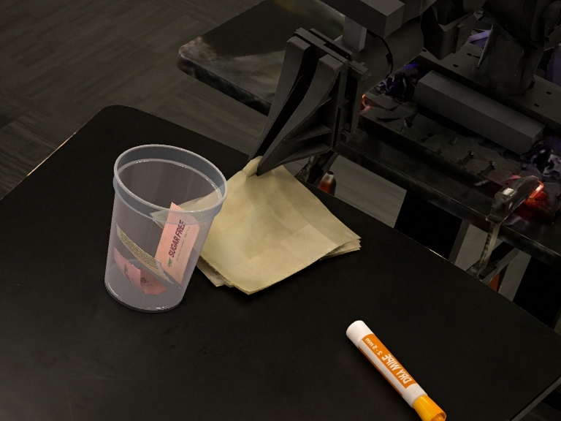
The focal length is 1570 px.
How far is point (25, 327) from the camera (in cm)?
123.0
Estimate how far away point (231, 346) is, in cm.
127.4
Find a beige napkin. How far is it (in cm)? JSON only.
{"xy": [263, 220], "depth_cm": 140.0}
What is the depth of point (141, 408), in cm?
118.7
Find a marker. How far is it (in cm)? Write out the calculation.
Location: (370, 341)
Edges: (377, 370), (393, 356)
Size in the image = sqrt((393 - 377)**2 + (370 - 356)**2) = 21 px
Real size ~ 1.7 cm
Distance = focal length * real size / size in the image = 1570 * 1.7 / 21 = 127.1 cm
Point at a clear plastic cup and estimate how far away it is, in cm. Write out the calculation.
Location: (161, 243)
Edges: (159, 312), (173, 146)
Size in the image = sqrt((173 - 159)**2 + (312 - 146)**2) = 167 px
Real size ~ 13.6 cm
Distance = focal length * real size / size in the image = 1570 * 13.6 / 167 = 127.9 cm
